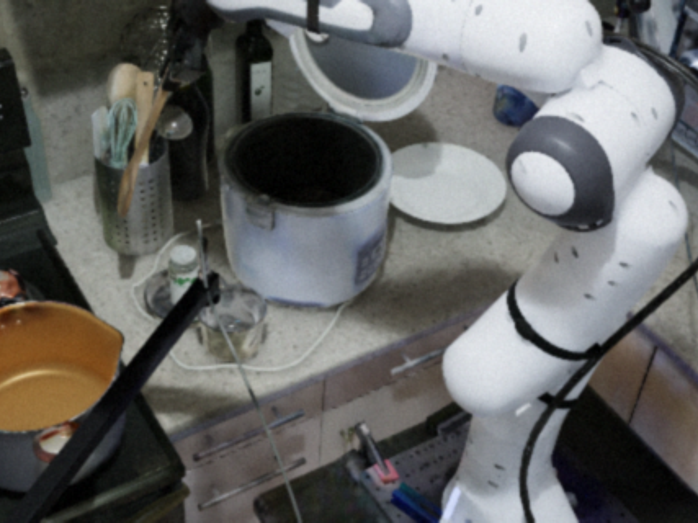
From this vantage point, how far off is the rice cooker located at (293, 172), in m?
1.88
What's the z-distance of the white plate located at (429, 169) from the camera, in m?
2.07
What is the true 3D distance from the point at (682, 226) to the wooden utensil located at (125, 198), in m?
0.81
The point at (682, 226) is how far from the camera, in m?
1.09
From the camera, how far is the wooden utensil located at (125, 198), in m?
1.58
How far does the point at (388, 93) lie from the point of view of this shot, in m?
1.77
